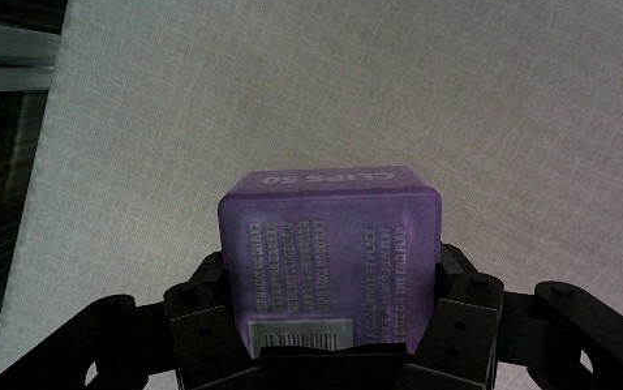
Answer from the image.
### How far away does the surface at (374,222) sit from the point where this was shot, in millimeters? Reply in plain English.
The surface at (374,222) sits 117 millimeters from the camera.

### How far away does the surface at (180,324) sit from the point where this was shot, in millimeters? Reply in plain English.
The surface at (180,324) sits 85 millimeters from the camera.

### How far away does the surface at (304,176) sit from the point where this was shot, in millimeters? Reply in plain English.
The surface at (304,176) sits 136 millimeters from the camera.

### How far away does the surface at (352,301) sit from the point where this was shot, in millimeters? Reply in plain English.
The surface at (352,301) sits 124 millimeters from the camera.

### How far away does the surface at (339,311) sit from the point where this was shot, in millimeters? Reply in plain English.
The surface at (339,311) sits 125 millimeters from the camera.

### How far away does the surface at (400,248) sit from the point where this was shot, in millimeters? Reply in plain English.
The surface at (400,248) sits 119 millimeters from the camera.

